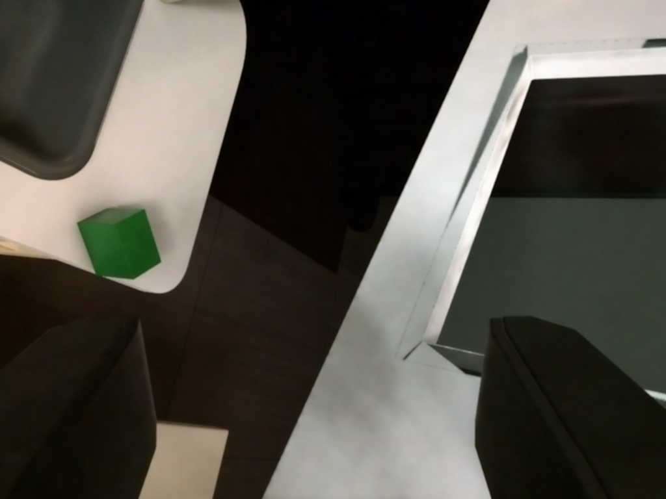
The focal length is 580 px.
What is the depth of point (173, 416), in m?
1.231
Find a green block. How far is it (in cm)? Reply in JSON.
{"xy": [110, 242], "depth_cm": 36.7}
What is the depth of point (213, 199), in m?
1.303
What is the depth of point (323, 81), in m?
1.675
